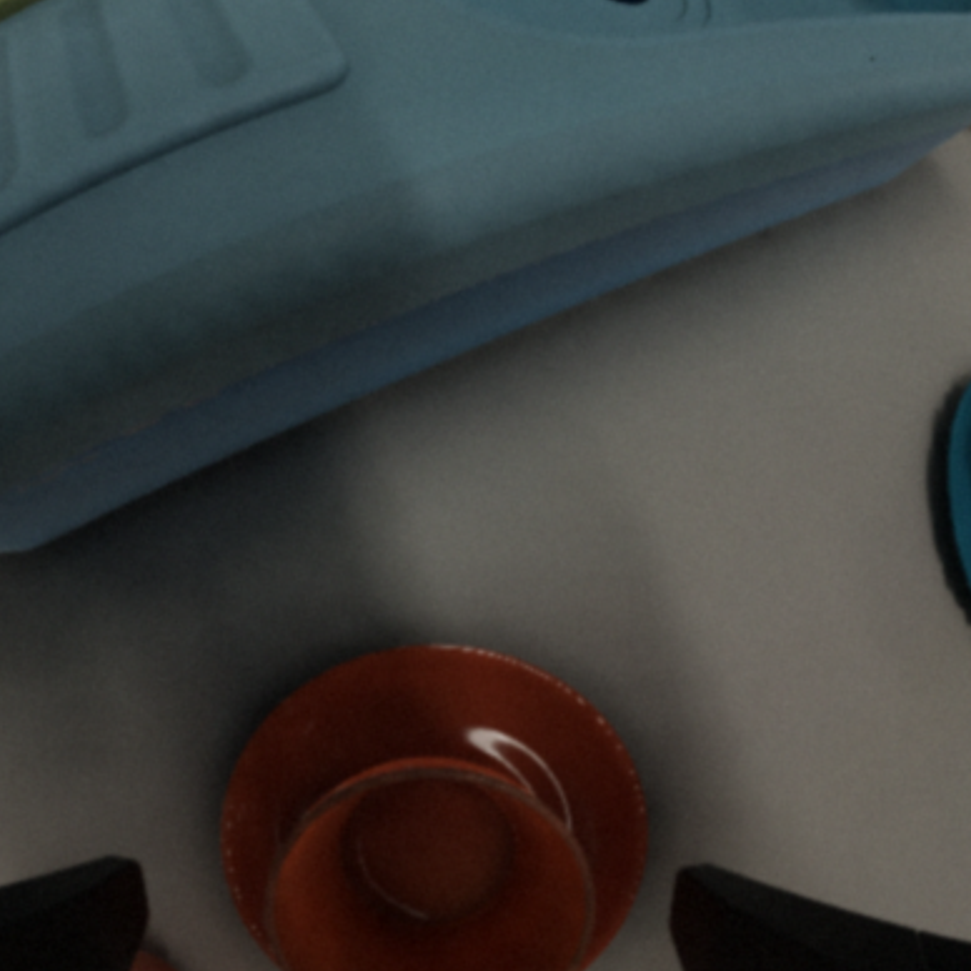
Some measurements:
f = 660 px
(1) From the jaws, how far left or right is the orange cup @ (404, 879)? I need it in millimeters.
Solution: 3 mm left, roughly.
(2) What is the two-direction offset between the gripper axis and the spot at (529, 514)? I need it in millimeters.
Solution: 27 mm right and 52 mm up, roughly.
(3) How far past the fingertips, in the pointing direction, is the spot at (529, 514)? I need it in millimeters.
Solution: About 87 mm.
